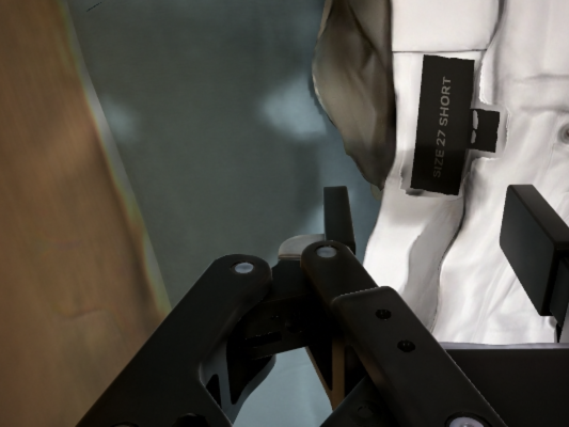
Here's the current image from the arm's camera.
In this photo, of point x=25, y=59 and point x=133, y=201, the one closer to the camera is point x=25, y=59.
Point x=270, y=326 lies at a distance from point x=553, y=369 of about 5.8 centimetres.
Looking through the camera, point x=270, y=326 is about 12.2 centimetres away.
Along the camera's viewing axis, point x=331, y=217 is 14.5 centimetres out.
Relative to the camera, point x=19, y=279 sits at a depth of 17.9 centimetres.
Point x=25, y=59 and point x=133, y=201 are 10.7 centimetres apart.
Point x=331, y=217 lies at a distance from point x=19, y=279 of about 10.5 centimetres.
